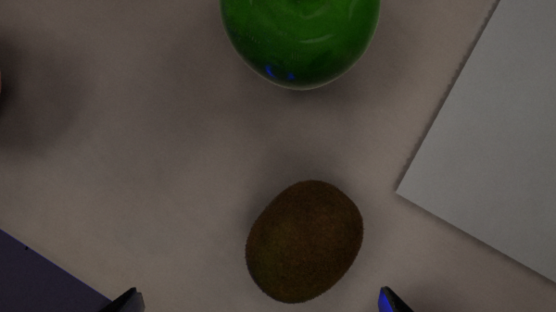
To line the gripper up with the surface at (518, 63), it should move 16.9 cm to the right and 6.4 cm up.
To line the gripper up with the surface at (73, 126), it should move 12.3 cm to the left and 2.9 cm up.
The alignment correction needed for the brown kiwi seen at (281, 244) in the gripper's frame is 0.8 cm to the right and 1.4 cm down.
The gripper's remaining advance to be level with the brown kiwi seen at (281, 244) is 4.4 cm.
